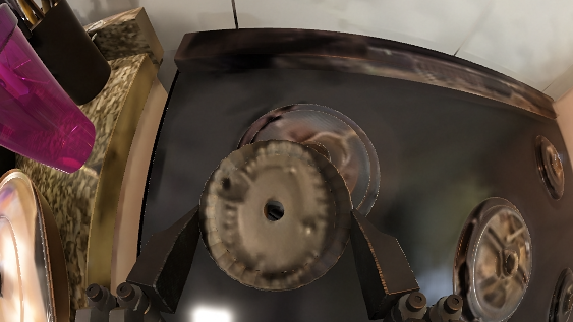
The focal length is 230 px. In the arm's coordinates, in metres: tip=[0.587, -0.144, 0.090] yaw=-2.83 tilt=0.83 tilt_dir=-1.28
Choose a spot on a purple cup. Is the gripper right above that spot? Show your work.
Purple cup: at (37, 128)
Going straight down, the gripper lands at: (277, 221)
Gap right in the picture ≈ -0.205 m
Gap up in the picture ≈ 0.045 m
Picture right, in the arm's axes = (cos(yaw), sin(yaw)) = (cos(-2.83), sin(-2.83)) = (-0.952, -0.307)
Picture up, in the arm's axes = (-sin(yaw), cos(yaw)) = (0.307, -0.952)
Move = gap right × picture right + gap up × picture up = -0.205 × (-0.952, -0.307) + 0.045 × (0.307, -0.952) = (0.209, 0.020) m
New position = tip + move = (0.587, -0.144) + (0.209, 0.020) = (0.796, -0.124) m
Length of the move = √(0.209² + 0.020²) = 0.210 m
Lined up (within 0.02 m)? 0.210 ≥ 0.02, so no
